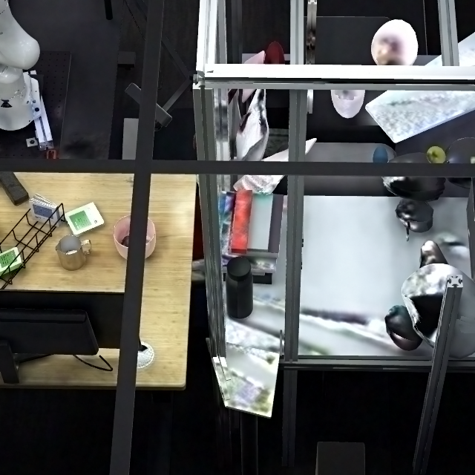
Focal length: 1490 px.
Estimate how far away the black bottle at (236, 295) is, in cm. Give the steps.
True size ≈ 7.7 cm
Endpoints: (226, 295), (253, 295)
Size in pixels = 253 - 226 = 27 px
Distance from the camera = focal length × true size / size in pixels = 1490 × 7.7 / 27 = 424.9 cm
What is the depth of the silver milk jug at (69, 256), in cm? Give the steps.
True size ≈ 10.2 cm
Endpoints: (63, 267), (79, 238)
Size in pixels = √((79 - 63)² + (267 - 238)²) = 33 px
Distance from the camera = focal length × true size / size in pixels = 1490 × 10.2 / 33 = 460.5 cm
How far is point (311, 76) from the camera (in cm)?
330.6
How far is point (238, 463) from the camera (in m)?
4.905
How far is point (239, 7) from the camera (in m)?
5.640
